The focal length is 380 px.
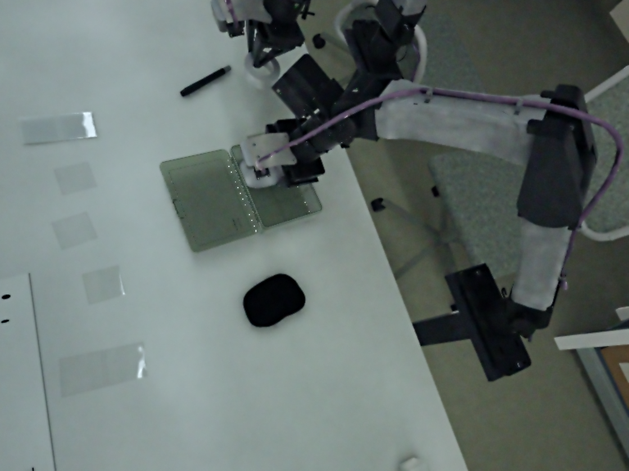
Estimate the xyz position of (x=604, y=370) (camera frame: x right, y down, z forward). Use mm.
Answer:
(1199, 558, 1582)

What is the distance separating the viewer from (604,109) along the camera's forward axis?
116.3cm

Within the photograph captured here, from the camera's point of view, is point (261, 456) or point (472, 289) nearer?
point (261, 456)

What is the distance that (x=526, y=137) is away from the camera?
0.387 m

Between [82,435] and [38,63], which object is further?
[38,63]

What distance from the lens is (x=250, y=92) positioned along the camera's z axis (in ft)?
2.565

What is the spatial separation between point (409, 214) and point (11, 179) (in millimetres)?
1336

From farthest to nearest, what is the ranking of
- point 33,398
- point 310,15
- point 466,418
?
point 310,15 → point 466,418 → point 33,398

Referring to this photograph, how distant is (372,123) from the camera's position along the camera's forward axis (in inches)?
18.84

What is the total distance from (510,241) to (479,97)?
933mm

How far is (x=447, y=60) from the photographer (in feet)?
4.903

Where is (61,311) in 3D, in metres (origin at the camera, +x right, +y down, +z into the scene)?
(-0.366, 0.111, 0.551)

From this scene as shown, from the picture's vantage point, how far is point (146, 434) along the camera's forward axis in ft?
1.744

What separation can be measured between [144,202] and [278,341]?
323 millimetres

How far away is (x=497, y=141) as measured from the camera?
412 mm

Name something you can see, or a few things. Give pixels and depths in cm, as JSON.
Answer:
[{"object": "clear rectangular strip", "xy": [113, 361], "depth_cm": 54.6}, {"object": "translucent green organiser box", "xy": [210, 193], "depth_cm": 64.4}, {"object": "translucent grey square", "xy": [72, 181], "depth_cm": 61.5}]

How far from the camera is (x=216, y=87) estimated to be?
0.762m

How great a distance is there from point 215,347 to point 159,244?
192 mm
